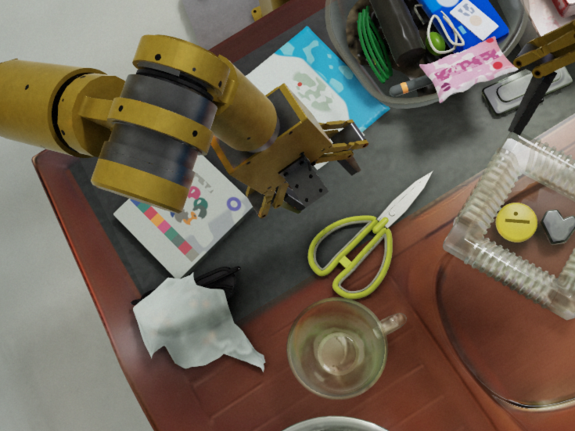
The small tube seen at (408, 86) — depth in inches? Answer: 36.6 in, roughly.
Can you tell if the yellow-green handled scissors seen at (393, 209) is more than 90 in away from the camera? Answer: no
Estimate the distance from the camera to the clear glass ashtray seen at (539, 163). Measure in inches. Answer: The clear glass ashtray seen at (539, 163) sits about 35.9 in away.
